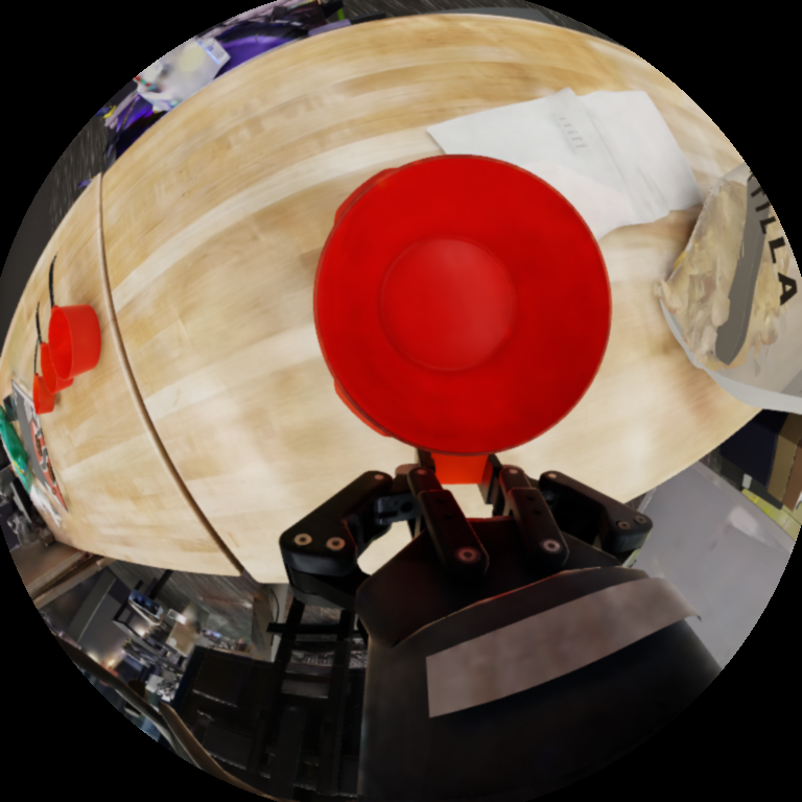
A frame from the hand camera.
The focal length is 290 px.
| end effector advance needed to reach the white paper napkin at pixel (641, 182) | 35 millimetres |
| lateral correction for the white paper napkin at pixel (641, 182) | right |
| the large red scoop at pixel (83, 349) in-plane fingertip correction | left: 381 millimetres, up: 87 millimetres |
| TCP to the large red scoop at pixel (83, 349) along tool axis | 26 millimetres |
